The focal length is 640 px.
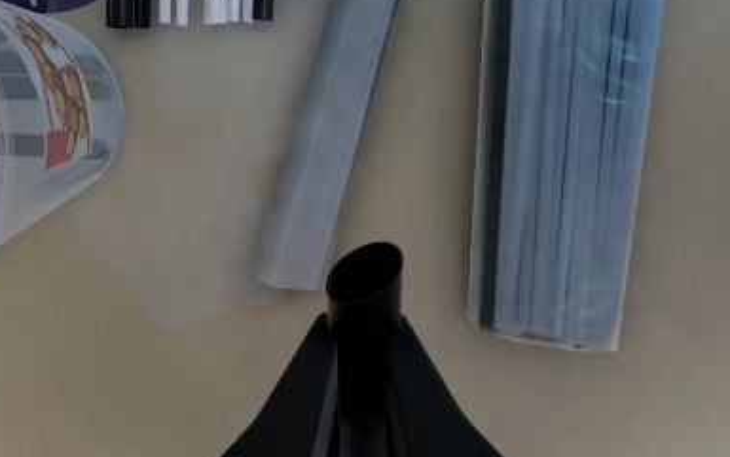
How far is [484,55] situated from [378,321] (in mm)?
274

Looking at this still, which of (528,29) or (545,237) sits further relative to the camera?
(545,237)

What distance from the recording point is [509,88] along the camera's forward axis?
33.0 centimetres

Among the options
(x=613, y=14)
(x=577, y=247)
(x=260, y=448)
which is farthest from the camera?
(x=577, y=247)

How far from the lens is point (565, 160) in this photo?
13.03 inches

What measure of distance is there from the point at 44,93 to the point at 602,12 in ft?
0.843

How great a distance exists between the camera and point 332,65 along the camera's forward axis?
1.093 ft

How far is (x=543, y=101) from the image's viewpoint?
326 millimetres

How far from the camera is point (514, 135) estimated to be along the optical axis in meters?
0.334

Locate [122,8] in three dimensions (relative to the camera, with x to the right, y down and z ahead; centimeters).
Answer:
(-12.4, -11.3, 32.1)

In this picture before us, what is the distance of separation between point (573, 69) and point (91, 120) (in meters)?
0.236

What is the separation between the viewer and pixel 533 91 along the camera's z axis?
326 mm

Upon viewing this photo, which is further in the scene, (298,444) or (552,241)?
(552,241)

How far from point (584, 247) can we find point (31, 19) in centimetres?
29.0

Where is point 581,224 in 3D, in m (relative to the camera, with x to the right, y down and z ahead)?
(0.114, -0.002, 0.338)

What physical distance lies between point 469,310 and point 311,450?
313mm

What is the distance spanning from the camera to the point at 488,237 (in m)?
0.352

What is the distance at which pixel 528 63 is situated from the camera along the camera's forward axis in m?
0.324

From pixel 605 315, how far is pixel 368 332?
0.955 feet

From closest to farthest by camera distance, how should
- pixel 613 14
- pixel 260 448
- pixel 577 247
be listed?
pixel 260 448 → pixel 613 14 → pixel 577 247

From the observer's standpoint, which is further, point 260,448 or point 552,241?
point 552,241

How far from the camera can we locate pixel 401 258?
9.2 cm

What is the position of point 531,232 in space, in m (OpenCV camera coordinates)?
(0.089, 0.002, 0.343)
